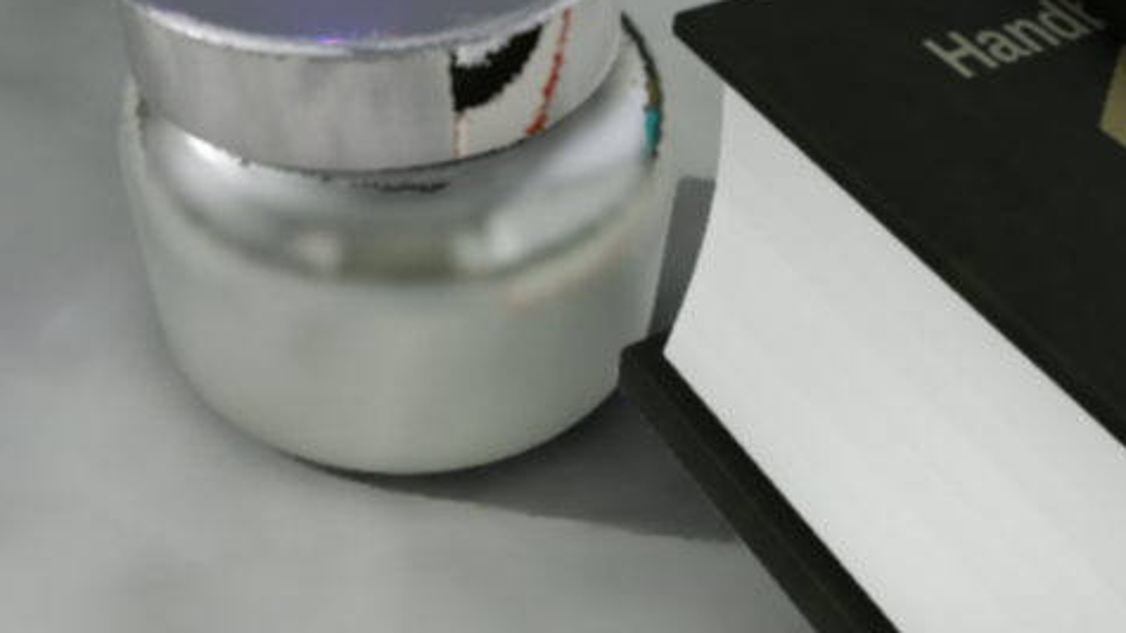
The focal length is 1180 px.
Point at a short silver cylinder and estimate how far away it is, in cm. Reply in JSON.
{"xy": [411, 368], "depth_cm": 14.4}
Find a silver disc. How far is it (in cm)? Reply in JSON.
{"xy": [288, 32], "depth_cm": 12.5}
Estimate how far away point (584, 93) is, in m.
0.144
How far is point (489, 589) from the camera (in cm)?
15.4
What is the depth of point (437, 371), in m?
0.145
